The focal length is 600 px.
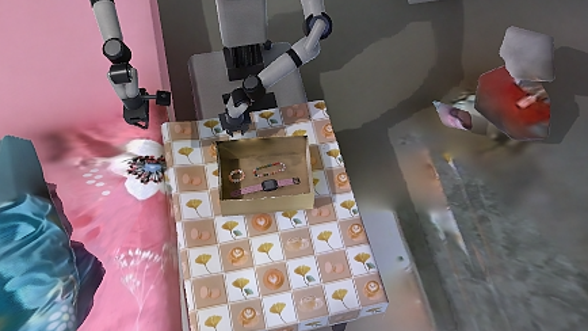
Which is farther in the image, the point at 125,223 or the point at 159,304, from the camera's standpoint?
the point at 125,223

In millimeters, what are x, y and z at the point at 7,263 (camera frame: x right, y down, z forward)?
(-826, 286, 1788)

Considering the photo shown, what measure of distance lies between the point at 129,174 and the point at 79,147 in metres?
0.210

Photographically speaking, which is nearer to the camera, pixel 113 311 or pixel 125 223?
pixel 113 311

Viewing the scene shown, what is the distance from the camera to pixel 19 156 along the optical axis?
2.022 metres

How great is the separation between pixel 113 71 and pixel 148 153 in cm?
43.9

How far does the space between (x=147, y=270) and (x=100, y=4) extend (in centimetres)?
79.2

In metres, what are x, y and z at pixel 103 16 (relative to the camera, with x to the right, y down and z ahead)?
(-0.530, -0.413, 1.735)

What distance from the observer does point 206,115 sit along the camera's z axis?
2534 mm

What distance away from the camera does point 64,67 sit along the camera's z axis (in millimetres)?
2291

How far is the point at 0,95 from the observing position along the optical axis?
222.5 cm

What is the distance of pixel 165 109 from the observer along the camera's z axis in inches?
88.50

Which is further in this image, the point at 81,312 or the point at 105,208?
the point at 105,208

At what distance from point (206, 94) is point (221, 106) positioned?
9.0 cm

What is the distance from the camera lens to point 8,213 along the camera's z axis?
73.60 inches

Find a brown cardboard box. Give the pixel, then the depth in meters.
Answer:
(286, 148), 2.103 meters

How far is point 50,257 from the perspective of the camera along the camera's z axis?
182.9 centimetres

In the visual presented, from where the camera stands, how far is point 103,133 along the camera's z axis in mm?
2142

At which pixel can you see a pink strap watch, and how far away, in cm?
(268, 183), 206.4 cm
